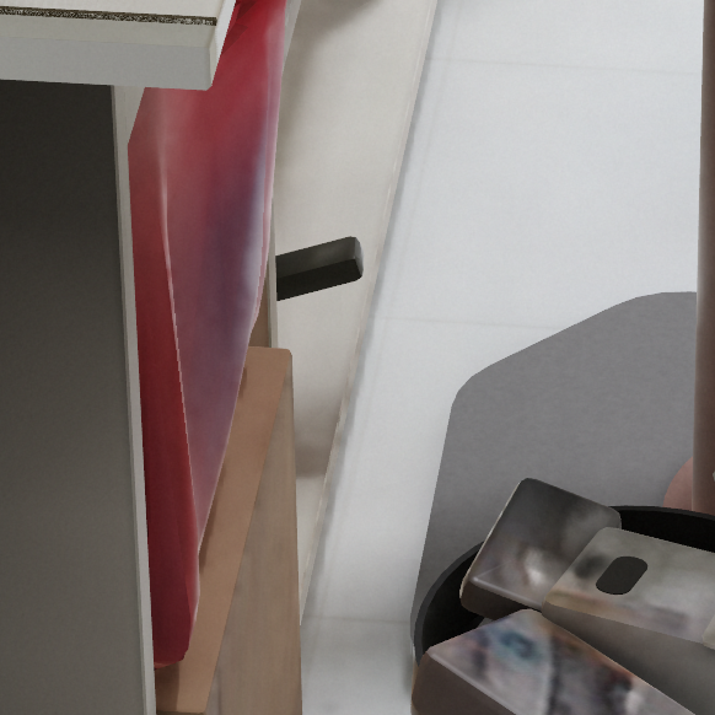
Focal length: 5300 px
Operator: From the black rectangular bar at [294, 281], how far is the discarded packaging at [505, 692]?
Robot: 0.48 metres
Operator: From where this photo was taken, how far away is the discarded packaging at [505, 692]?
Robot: 2.53 metres
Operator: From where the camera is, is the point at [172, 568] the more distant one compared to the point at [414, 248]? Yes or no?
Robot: no
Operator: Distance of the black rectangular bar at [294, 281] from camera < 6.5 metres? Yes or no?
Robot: yes
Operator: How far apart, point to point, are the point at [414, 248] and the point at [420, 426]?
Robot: 0.19 metres
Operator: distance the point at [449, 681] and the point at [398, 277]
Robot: 0.81 metres
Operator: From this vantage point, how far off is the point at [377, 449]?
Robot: 3.17 metres
